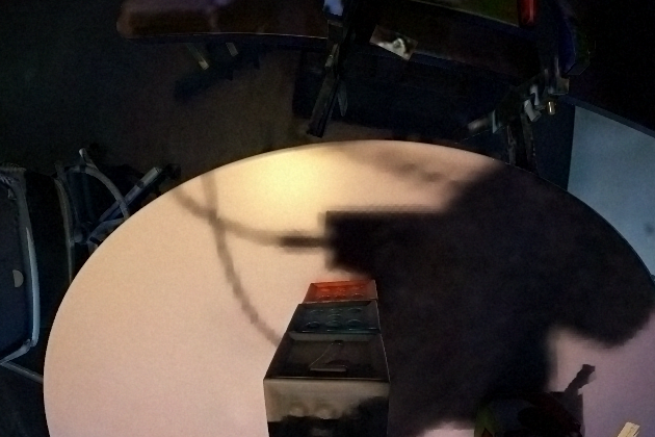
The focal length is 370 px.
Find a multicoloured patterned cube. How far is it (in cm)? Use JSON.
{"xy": [538, 405], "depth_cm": 29.8}
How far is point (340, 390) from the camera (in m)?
0.149
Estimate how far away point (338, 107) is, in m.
1.286
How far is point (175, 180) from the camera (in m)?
1.306
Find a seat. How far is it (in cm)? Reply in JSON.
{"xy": [4, 284], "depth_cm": 54.8}
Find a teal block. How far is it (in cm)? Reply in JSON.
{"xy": [339, 315], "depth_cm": 22.7}
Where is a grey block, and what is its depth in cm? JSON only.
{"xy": [322, 380], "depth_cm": 14.8}
